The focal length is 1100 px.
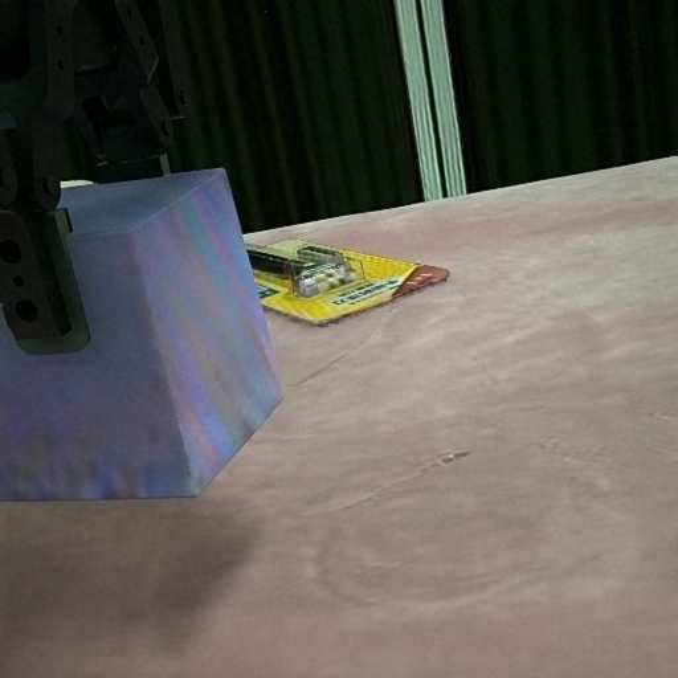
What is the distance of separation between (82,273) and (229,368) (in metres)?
0.06

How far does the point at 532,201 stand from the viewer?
784mm

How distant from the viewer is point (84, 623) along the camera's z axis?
354 millimetres

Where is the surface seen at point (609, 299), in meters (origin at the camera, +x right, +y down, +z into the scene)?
(0.138, -0.020, 0.560)

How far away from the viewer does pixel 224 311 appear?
0.32 m

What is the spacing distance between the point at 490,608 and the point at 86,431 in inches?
5.03

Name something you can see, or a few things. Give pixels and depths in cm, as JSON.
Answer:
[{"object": "yellow blister card", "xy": [295, 272], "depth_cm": 64.7}]

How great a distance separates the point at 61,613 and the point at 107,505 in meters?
0.08

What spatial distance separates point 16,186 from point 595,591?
0.20m

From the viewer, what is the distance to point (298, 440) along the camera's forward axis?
1.513ft

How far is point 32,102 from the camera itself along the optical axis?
270 mm

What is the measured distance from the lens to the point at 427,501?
1.286 ft

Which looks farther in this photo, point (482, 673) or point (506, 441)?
point (506, 441)

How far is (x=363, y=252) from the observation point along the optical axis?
0.73m

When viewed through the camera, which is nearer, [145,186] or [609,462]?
[145,186]

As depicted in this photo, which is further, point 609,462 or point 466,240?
point 466,240

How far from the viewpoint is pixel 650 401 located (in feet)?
1.44

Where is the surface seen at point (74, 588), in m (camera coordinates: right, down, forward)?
(-0.090, 0.085, 0.376)
